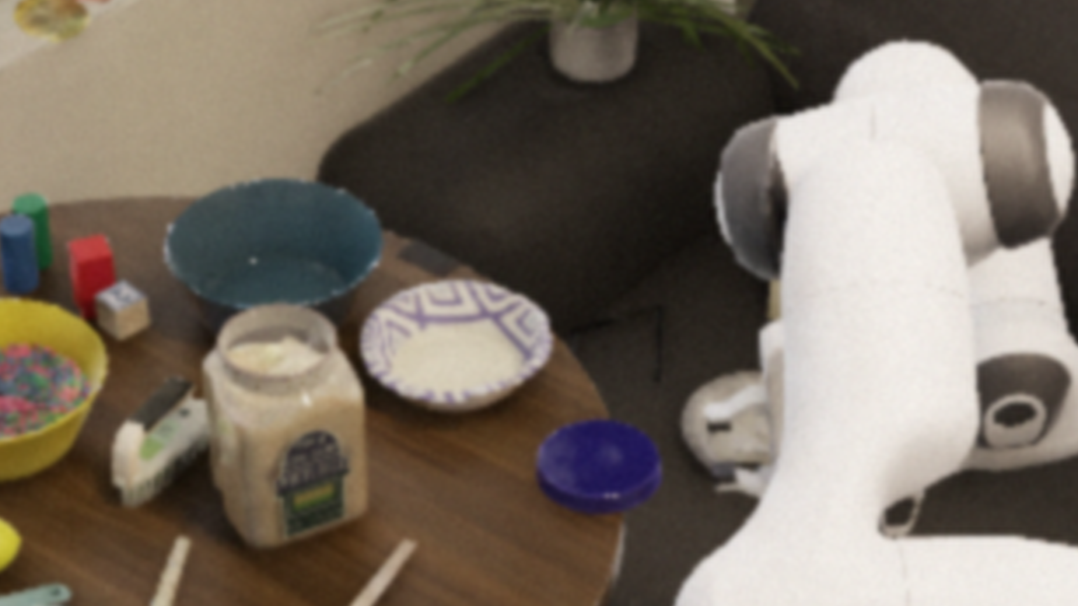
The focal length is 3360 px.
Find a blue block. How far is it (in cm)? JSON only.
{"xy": [15, 271], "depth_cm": 273.1}
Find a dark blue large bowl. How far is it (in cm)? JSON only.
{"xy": [320, 222], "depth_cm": 274.9}
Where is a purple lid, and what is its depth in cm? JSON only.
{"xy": [617, 481], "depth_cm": 252.7}
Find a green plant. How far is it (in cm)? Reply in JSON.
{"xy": [586, 29], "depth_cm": 369.0}
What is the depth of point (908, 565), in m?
1.878
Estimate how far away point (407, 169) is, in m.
3.662
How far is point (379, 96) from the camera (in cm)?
380.6
